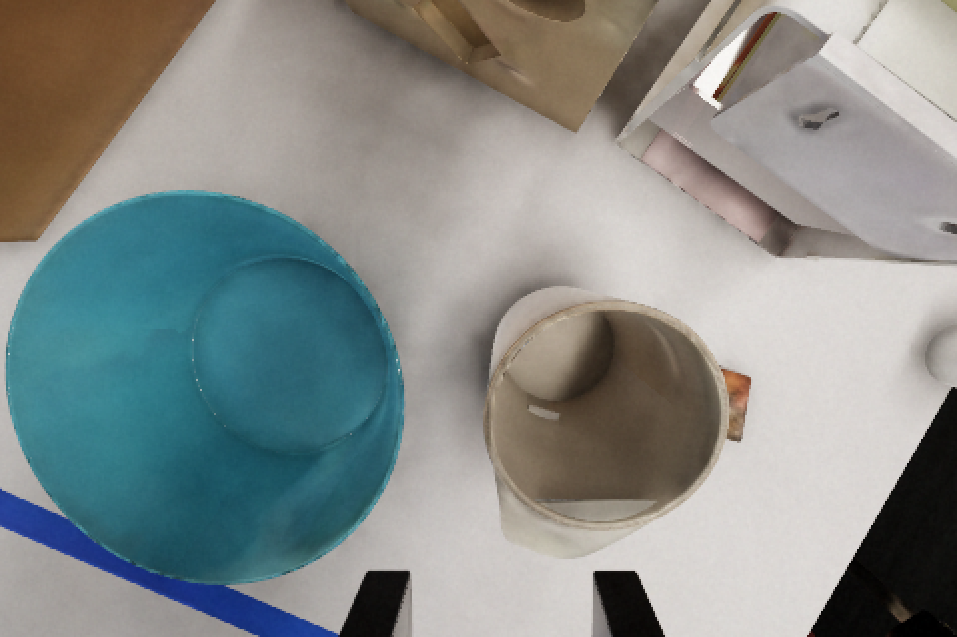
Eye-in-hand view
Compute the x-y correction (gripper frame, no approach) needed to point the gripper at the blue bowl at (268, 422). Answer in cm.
To center the blue bowl at (268, 422) on the tool axis, the gripper moves 14.0 cm to the left and 3.6 cm down.
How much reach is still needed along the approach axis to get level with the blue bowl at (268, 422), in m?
Still 0.173 m.
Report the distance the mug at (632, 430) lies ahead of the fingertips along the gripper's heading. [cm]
11.3 cm forward.
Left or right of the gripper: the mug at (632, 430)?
The answer is right.
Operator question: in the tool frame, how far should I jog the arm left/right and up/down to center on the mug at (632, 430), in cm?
The sideways and vertical offset from the gripper's axis to the mug at (632, 430) is 6.0 cm to the right and 1.5 cm down.
